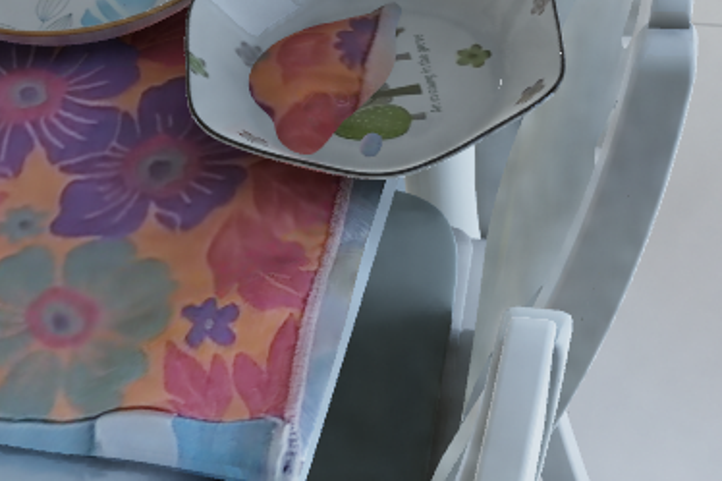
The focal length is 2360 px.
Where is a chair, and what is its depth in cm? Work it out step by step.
Location: (527, 396)
Endpoints: (484, 388), (555, 409)
Size in the image = sqrt((555 - 484)^2 + (409 - 388)^2) = 74 px
Actual size ≈ 2.8 cm
Distance from the camera = focal length * actual size / size in the image = 2360 * 2.8 / 74 = 89.3 cm
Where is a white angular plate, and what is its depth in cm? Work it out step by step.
Location: (450, 26)
Endpoints: (185, 48), (563, 48)
Size in the image = 563 - 185 = 378 px
Actual size ≈ 19.3 cm
Distance from the camera = focal length * actual size / size in the image = 2360 * 19.3 / 378 = 120.5 cm
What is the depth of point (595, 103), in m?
1.215
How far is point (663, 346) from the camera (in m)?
2.062
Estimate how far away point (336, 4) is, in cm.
126.5
